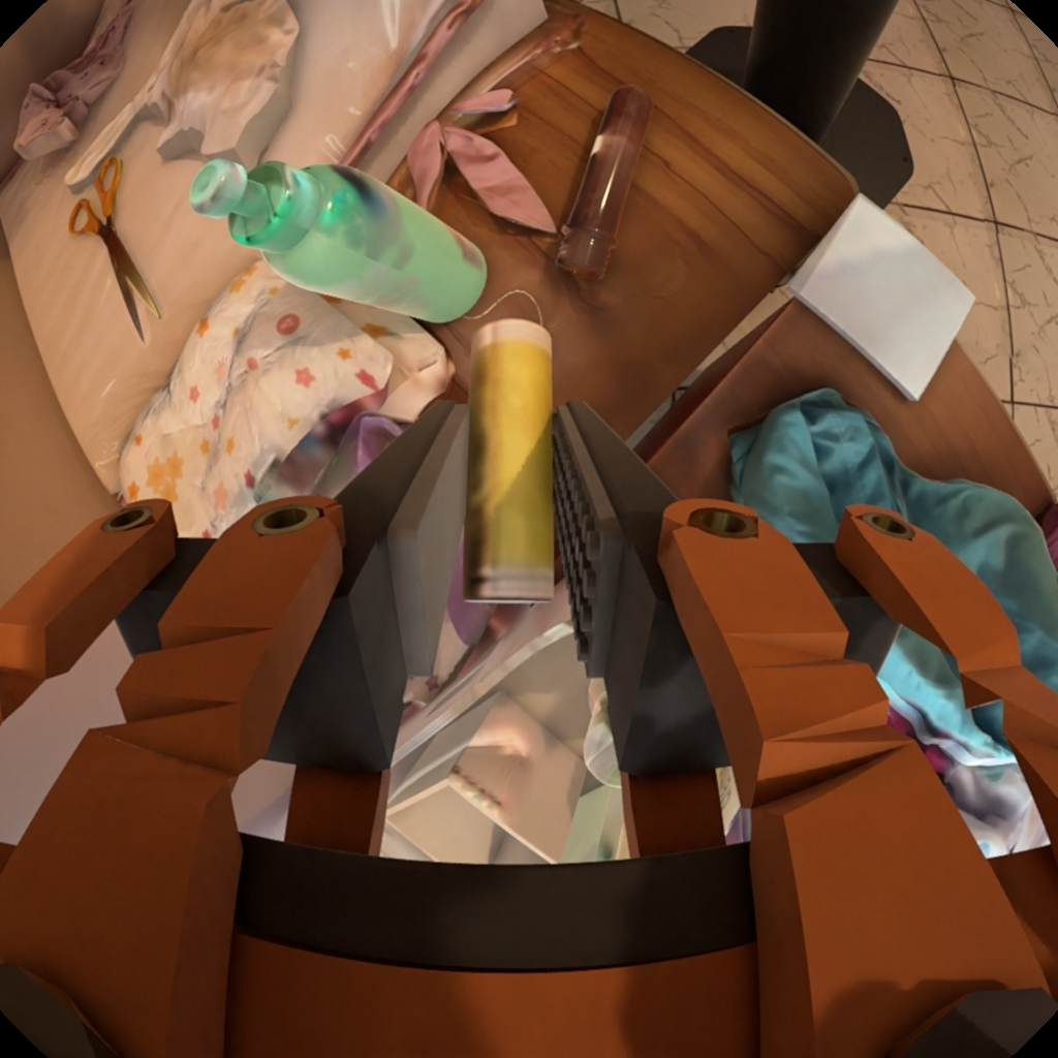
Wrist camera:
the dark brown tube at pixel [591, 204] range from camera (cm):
22
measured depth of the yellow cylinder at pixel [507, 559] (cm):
9
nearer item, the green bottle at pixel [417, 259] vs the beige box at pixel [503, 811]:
green bottle
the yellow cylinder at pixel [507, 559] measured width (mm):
18
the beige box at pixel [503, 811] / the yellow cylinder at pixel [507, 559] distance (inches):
8
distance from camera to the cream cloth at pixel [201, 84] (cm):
19
